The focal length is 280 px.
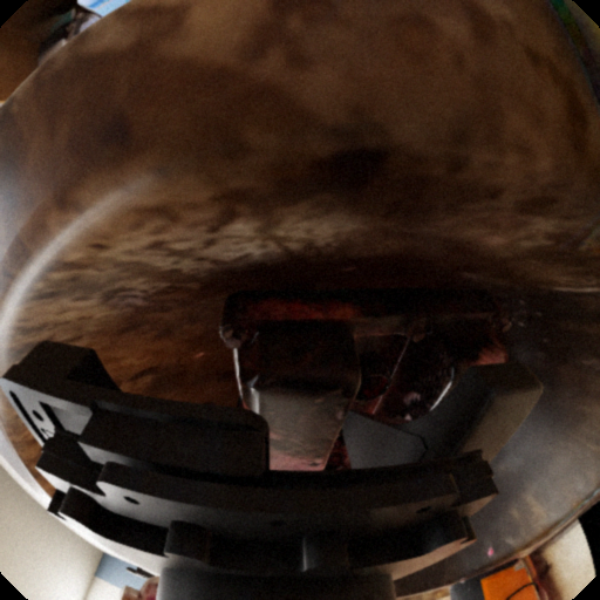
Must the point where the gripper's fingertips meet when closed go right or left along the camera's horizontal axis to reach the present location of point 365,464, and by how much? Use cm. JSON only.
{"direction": "right", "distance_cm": 4.1}

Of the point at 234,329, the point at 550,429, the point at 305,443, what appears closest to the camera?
the point at 234,329

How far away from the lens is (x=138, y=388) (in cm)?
24.9

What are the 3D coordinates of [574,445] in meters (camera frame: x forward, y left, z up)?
(0.182, -0.327, -0.174)

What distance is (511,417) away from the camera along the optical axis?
49 mm

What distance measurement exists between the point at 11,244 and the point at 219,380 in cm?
32.7

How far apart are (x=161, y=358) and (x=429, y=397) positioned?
9.30 inches

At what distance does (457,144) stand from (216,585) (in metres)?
0.092

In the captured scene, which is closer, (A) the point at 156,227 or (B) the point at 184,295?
(A) the point at 156,227

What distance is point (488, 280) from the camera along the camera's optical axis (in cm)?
16.4

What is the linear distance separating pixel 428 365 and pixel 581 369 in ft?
0.614

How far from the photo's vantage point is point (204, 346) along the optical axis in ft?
0.938

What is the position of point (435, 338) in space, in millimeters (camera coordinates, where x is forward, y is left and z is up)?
(148, -78, -22)

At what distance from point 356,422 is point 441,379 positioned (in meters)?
0.057

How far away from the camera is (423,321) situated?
0.146 meters

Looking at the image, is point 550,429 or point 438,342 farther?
point 550,429

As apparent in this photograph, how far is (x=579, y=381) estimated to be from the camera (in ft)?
0.547

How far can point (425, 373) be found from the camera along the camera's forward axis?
6.13 inches

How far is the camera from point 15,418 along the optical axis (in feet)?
0.369

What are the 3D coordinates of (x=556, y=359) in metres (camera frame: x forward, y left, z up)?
(0.186, -0.249, -0.057)

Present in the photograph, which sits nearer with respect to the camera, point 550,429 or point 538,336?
point 538,336

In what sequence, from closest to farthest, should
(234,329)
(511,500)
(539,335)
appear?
(234,329) < (539,335) < (511,500)

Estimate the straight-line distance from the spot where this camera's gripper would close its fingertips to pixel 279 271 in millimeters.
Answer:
88

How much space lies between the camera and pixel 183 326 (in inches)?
8.89

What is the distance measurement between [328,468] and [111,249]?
0.331m

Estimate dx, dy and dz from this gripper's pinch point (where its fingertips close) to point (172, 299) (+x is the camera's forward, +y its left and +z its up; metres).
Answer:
(0.011, 0.068, 0.066)

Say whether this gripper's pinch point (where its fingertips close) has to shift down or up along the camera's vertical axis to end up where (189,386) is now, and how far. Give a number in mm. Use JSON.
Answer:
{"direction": "down", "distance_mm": 42}
